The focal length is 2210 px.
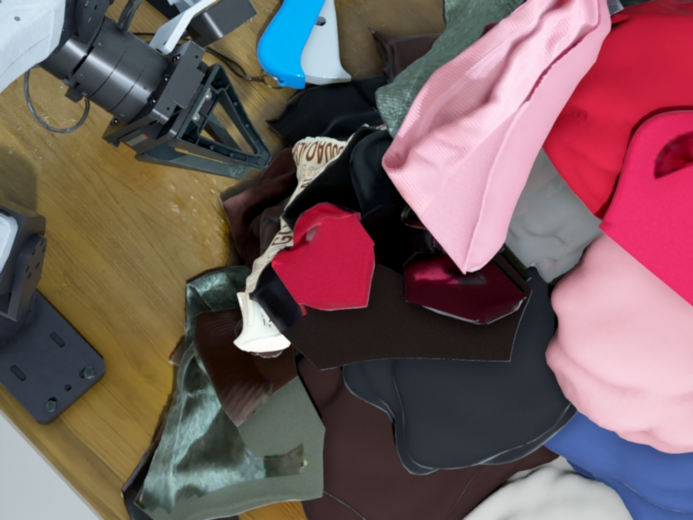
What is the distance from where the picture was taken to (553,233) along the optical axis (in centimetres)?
160.4

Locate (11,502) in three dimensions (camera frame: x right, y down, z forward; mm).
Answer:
(-371, 269, 2447)

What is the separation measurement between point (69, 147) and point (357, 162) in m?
0.303

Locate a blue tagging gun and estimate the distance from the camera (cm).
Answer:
[298, 31], 180.1 cm

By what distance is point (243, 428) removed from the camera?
1.627 metres

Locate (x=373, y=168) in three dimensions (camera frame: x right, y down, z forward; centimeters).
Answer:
(1.9, -6.6, 158.7)

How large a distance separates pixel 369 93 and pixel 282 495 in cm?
36.1

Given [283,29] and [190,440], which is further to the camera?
[283,29]

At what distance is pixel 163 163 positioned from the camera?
1.629 m

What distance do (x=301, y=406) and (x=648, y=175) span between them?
30.6 cm

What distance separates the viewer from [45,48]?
1.470 m

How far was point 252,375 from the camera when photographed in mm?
1612

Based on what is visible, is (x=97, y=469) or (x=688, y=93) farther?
(x=97, y=469)

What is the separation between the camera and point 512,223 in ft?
5.251

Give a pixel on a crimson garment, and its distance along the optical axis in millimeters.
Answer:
(313, 274), 1546 millimeters

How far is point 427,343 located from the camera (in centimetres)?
156.2

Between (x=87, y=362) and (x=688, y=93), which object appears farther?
(x=87, y=362)

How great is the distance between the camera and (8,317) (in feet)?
5.414

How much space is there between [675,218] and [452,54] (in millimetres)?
204

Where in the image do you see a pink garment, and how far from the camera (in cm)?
(498, 108), 153.0 cm
